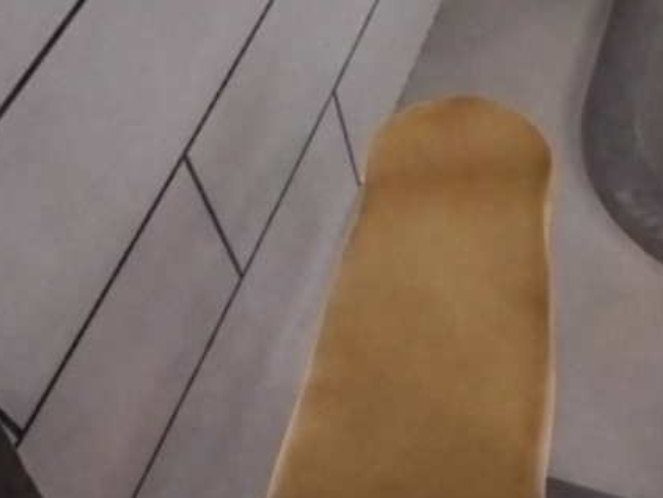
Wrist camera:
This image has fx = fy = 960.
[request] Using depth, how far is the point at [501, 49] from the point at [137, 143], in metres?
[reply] 0.139 metres
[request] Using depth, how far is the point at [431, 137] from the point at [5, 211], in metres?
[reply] 0.065 metres
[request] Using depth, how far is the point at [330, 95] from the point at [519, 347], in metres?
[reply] 0.096 metres
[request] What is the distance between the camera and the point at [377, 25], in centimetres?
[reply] 22.5 centimetres
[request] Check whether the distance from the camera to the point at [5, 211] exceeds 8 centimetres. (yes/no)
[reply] Yes
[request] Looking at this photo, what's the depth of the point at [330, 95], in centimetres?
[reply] 20.7 centimetres
